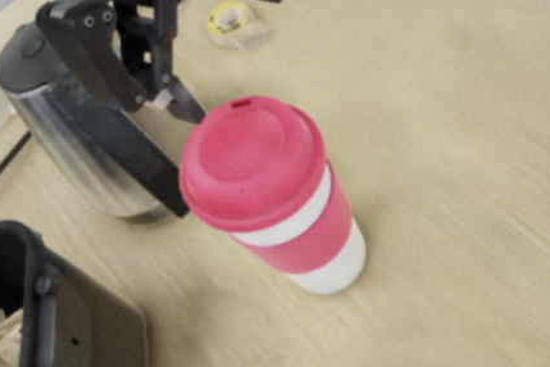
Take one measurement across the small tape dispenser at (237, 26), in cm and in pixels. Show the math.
Actual size ≈ 5.2 cm
Edges: (218, 44), (252, 13)
Size in the image = √((252 - 218)² + (44 - 13)²) = 46 px
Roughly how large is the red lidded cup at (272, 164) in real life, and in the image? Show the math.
Actual size ≈ 8.9 cm
Edges: (181, 164), (325, 164)
Size in the image = 325 - 181 = 144 px
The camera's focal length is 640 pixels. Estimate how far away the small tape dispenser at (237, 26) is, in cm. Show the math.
Depth = focal length · actual size / size in the image = 640 · 5.2 / 46 = 72.3 cm
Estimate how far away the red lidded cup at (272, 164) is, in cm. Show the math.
Depth = focal length · actual size / size in the image = 640 · 8.9 / 144 = 39.6 cm
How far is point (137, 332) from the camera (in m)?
0.534
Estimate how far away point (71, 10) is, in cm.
27.7
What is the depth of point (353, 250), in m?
0.497
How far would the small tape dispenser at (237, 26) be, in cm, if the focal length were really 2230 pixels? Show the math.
Depth = focal length · actual size / size in the image = 2230 · 5.2 / 46 = 252.1 cm
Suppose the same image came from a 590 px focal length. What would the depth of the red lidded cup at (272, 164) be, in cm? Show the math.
Depth = focal length · actual size / size in the image = 590 · 8.9 / 144 = 36.5 cm
